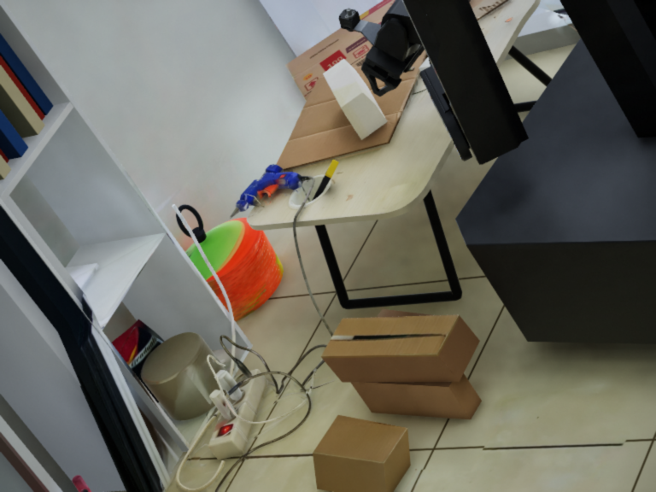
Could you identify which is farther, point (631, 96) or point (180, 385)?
point (180, 385)

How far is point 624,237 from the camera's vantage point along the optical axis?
10.409 ft

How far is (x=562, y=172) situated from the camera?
3.39 metres

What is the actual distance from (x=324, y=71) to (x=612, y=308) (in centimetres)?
100.4

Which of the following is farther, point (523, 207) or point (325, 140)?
point (325, 140)

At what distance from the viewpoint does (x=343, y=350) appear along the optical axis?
3.55m

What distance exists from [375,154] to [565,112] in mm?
391

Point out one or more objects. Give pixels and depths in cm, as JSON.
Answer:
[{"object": "long brown cardboard container", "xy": [453, 343], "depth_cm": 343.3}, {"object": "white foam block", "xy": [352, 102], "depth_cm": 378.7}, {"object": "short brown cardboard block", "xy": [347, 468], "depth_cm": 347.9}, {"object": "blue glue gun", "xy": [275, 179], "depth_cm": 383.8}]

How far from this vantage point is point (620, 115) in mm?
3430

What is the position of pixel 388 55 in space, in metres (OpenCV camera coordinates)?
(0.098, -0.310, 3.599)

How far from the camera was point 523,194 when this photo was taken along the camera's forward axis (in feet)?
11.16

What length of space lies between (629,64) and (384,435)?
2.294ft

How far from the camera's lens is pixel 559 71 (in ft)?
11.92

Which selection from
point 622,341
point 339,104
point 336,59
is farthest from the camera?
point 336,59

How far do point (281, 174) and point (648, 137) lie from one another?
753 mm

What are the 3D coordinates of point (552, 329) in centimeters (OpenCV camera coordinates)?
(34.5, 12.8, 341.7)

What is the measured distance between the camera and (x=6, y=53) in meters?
3.64

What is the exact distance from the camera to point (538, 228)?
3.31 m
